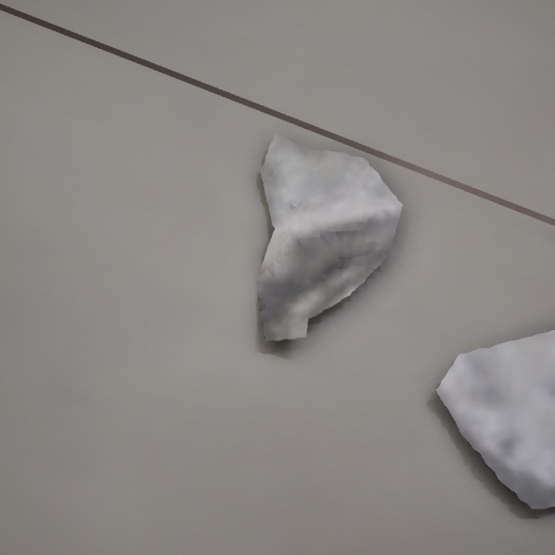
How far is the crumpled white paper at (340, 217) from where the picture was taken?
1) 36.4 cm
2) 17.1 cm
3) 8.0 cm
4) 77.5 cm
Answer: 4
Next, the distance between the crumpled white paper at (340, 217) and the spot at pixel (522, 135).
1) 9.4 cm
2) 14.9 cm
3) 23.5 cm
Answer: 1
Can you tell how far the spot at pixel (383, 241) is from the camera?
1) 37.4 cm
2) 77.2 cm
Answer: 2
distance from camera to the spot at pixel (104, 12)?
1) 84.1 cm
2) 17.7 cm
3) 38.6 cm
4) 8.1 cm
Answer: 1
Measure the straight-line distance from the spot at pixel (383, 241) to the spot at pixel (15, 450).
1) 27.8 cm
2) 16.7 cm
Answer: 2
Tell me the distance from the viewpoint to the spot at pixel (77, 245).
1) 78.4 cm
2) 41.5 cm
Answer: 1
Can you tell how far the spot at pixel (397, 472) is from the camera?
1) 73.8 cm
2) 136.1 cm
Answer: 1
